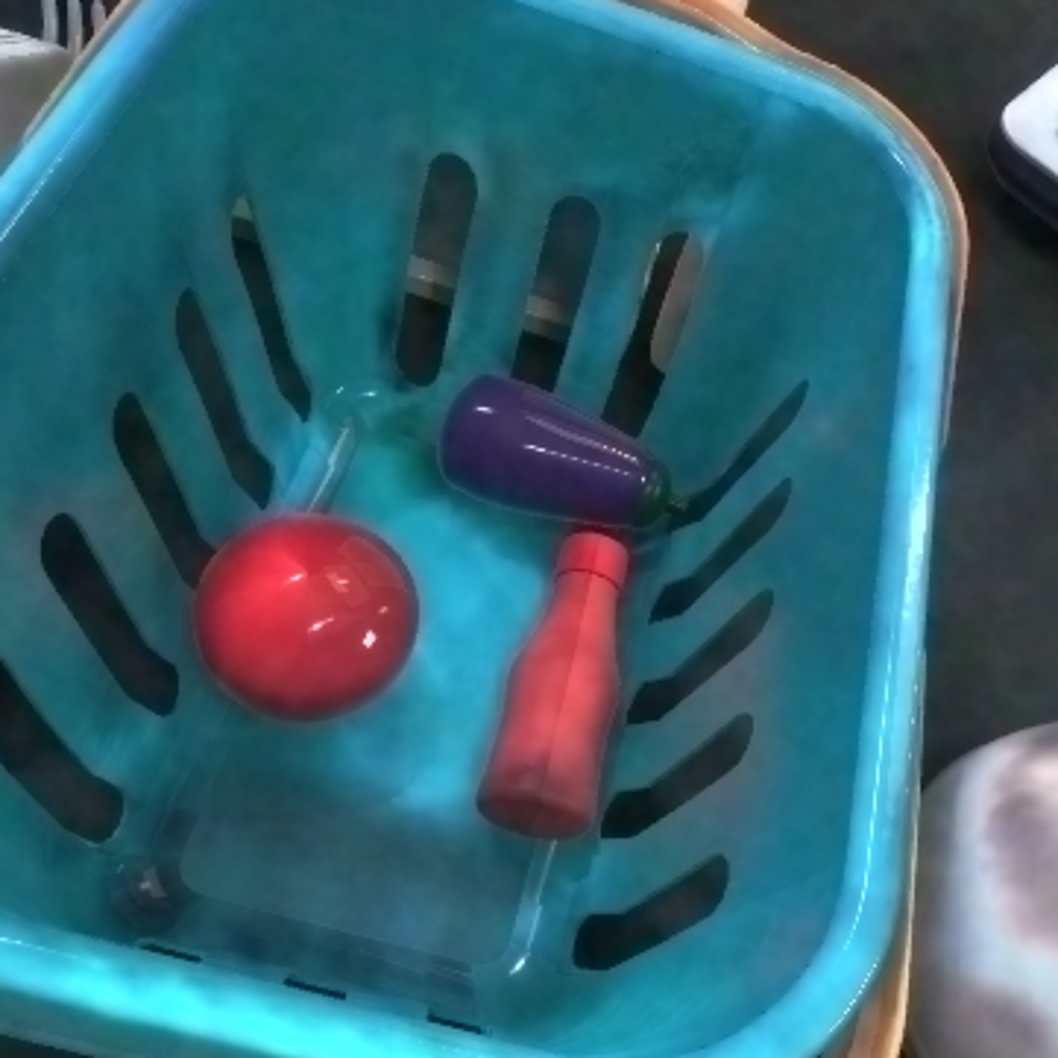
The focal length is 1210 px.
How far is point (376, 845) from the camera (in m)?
0.30
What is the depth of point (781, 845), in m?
0.22
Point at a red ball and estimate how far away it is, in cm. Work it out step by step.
Location: (338, 625)
Edges: (193, 618), (419, 618)
Apparent span = 419 - 193 = 226 px
Physical span ≈ 5.2 cm
Depth = focal length · physical span / apparent span = 1210 · 5.2 / 226 = 27.8 cm
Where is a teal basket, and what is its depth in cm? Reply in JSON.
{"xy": [315, 30], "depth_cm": 28.0}
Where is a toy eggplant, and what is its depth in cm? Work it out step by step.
Location: (587, 482)
Edges: (442, 421), (688, 503)
Apparent span = √((688 - 442)² + (503 - 421)²) = 259 px
Physical span ≈ 7.3 cm
Depth = focal length · physical span / apparent span = 1210 · 7.3 / 259 = 34.1 cm
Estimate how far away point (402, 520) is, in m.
0.35
